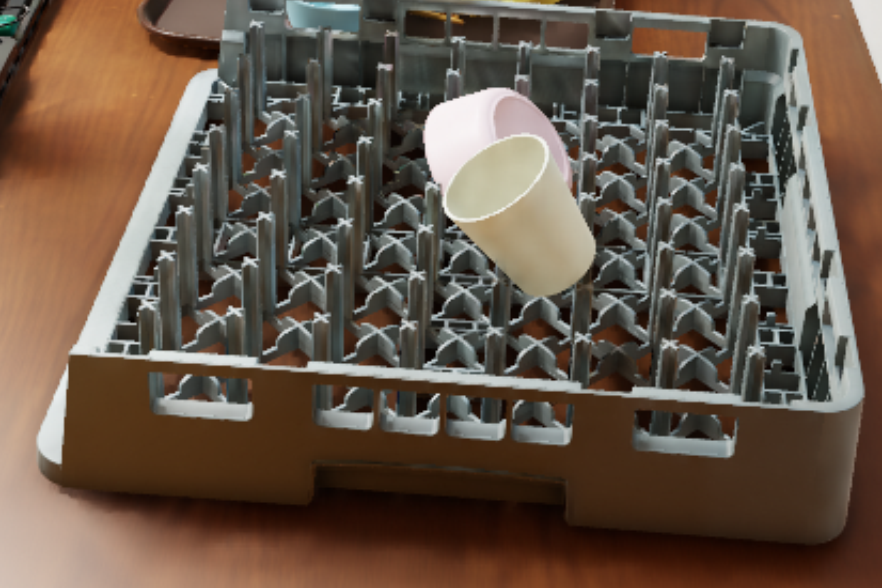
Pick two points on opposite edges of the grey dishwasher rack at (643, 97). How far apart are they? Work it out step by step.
Real span: about 50.8 cm
Edges: (126, 232), (845, 287)
Apparent span = sqrt((845 - 126)^2 + (287 - 232)^2) = 721 px
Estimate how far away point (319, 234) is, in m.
1.303
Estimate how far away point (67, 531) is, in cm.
107.1
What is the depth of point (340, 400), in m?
1.188
